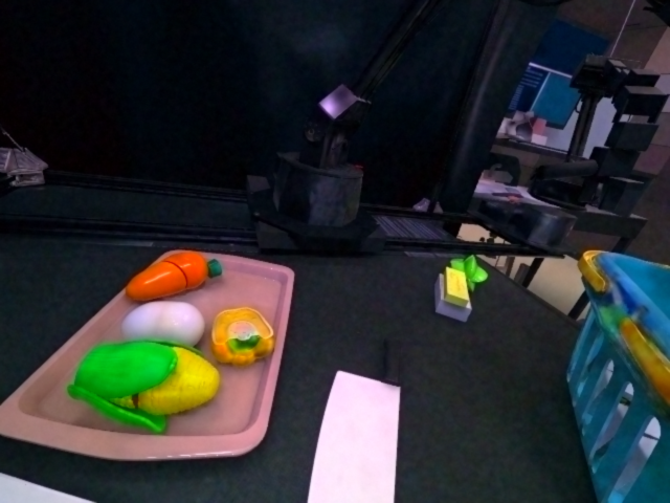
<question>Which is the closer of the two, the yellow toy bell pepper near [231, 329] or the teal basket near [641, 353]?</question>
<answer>teal basket</answer>
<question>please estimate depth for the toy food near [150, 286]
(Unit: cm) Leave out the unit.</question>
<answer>26.4</answer>
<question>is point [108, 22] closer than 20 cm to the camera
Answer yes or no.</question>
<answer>no</answer>
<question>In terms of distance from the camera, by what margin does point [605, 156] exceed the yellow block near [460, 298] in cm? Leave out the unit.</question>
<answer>10.6</answer>
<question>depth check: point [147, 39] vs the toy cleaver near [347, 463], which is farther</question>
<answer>point [147, 39]</answer>
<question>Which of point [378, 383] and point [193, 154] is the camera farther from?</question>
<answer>point [193, 154]</answer>
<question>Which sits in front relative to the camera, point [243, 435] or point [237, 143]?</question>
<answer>point [243, 435]</answer>
